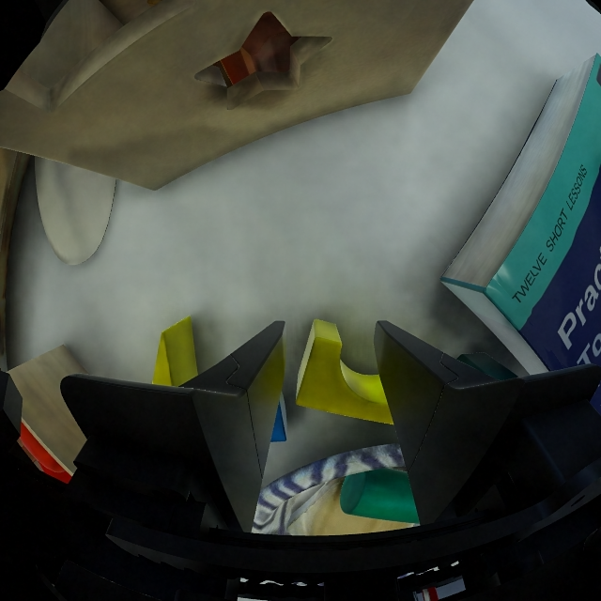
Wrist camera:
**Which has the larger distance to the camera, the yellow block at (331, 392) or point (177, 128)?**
the yellow block at (331, 392)

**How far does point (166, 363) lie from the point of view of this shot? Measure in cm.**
10.9 cm

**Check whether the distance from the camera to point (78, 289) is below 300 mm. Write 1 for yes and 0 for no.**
1

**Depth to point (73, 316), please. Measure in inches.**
5.5 in

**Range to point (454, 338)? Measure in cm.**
13.2 cm

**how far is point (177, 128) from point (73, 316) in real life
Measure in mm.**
133 mm

